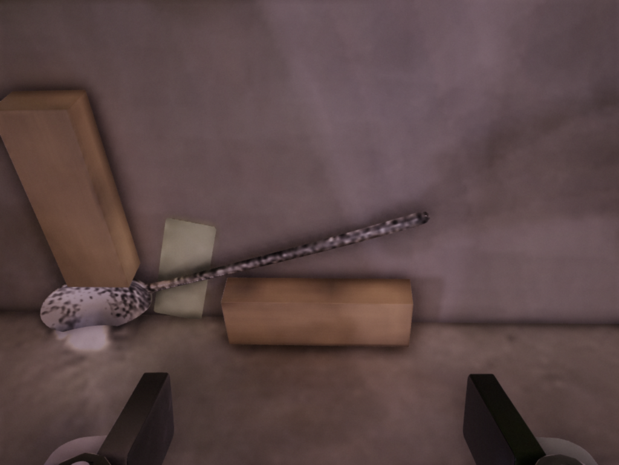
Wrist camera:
Between the spoon at (120,303) and the light brown block at (277,318), what's the distance (millimeters)? Use a full sentence. -> A straight line from the spoon at (120,303) to the light brown block at (277,318) would be 72 millimeters long.
Depth estimate for the spoon at (120,303), please. (Unit: millimeters) Use a full sentence. -> The z-distance from the camera to the spoon at (120,303) is 234 millimeters.
For this image, determine the depth of the spot at pixel (449,244). (Unit: millimeters) Use a full sentence. -> The distance between the lens and the spot at pixel (449,244) is 206 millimeters.
The light brown block at (277,318) or the spot at pixel (23,2), farther from camera? Use a full sentence. -> Between the spot at pixel (23,2) and the light brown block at (277,318), the one that lies farther from the camera is the light brown block at (277,318).
